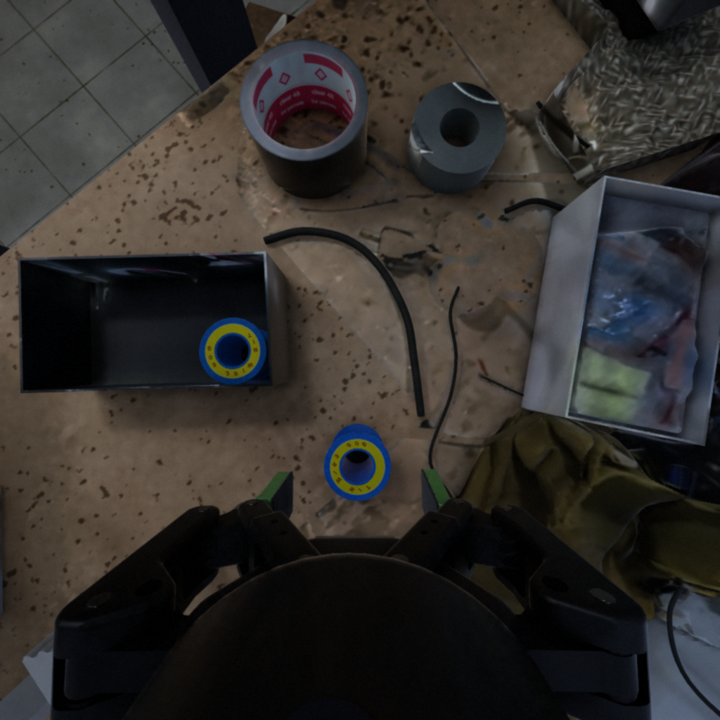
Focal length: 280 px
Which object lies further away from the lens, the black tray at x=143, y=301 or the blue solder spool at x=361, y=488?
the black tray

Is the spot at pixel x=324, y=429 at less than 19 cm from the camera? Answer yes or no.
no

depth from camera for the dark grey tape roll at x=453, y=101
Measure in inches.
approximately 9.5 in

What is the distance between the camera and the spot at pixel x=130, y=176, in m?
approximately 0.265 m

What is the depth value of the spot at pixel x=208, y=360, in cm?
approximately 21.2 cm

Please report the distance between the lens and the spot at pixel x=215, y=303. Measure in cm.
approximately 25.9 cm

